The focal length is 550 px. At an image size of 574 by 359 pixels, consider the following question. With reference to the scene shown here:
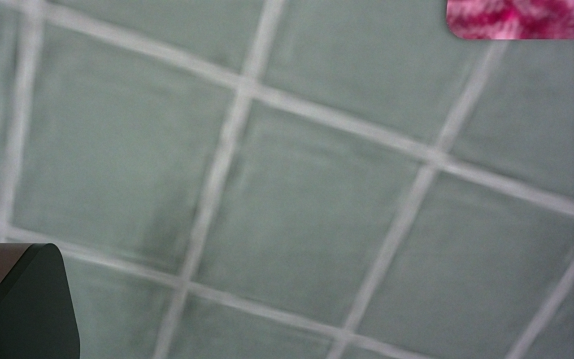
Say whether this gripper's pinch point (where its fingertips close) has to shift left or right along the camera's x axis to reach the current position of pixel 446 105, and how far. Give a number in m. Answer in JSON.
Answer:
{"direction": "right", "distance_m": 0.022}

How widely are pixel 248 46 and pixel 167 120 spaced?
0.021m

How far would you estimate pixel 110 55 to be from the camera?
0.099m

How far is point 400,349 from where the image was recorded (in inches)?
5.10

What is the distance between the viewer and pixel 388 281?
121 millimetres

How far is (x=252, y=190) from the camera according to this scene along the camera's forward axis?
111mm

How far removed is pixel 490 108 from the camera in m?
0.104

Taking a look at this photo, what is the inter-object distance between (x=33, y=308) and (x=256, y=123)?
55 mm

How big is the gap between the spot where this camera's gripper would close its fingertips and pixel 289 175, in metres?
0.040

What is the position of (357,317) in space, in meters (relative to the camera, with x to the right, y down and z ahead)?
(0.016, 0.031, 0.125)

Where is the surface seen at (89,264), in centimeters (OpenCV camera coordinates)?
(-4.3, 1.9, 11.9)

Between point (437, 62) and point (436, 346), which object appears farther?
point (436, 346)

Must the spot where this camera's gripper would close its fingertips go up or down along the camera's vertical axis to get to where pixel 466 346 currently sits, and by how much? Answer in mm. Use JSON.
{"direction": "down", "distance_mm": 24}

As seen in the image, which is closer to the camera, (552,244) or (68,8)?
(68,8)

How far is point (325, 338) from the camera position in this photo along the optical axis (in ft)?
0.420

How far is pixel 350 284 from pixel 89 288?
0.058 metres

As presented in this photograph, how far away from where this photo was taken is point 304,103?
0.103 meters

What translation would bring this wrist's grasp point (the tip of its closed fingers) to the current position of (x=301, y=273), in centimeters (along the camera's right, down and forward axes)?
(-0.4, 0.5, 4.6)

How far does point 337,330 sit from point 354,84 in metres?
0.058

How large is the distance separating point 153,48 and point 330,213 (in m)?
0.047

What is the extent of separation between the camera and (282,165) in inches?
4.29

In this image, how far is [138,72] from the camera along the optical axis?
0.331ft

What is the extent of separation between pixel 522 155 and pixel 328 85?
41mm

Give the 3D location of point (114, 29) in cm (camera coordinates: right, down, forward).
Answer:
(-3.1, -2.7, 9.7)
